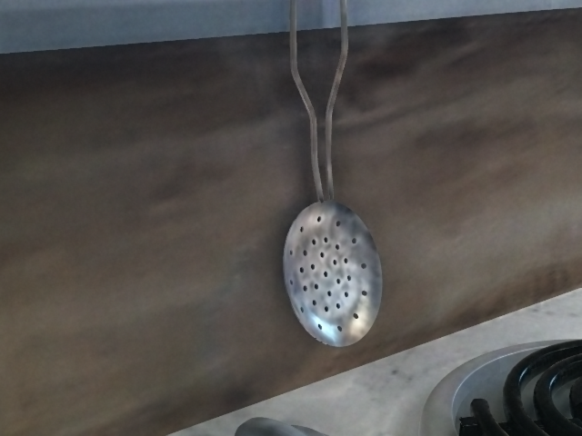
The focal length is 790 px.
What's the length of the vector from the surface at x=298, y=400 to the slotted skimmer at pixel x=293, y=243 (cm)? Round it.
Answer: 6 centimetres
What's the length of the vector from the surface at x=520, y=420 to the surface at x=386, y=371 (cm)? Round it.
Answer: 8 centimetres
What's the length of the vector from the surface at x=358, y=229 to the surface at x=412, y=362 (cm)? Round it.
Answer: 7 centimetres
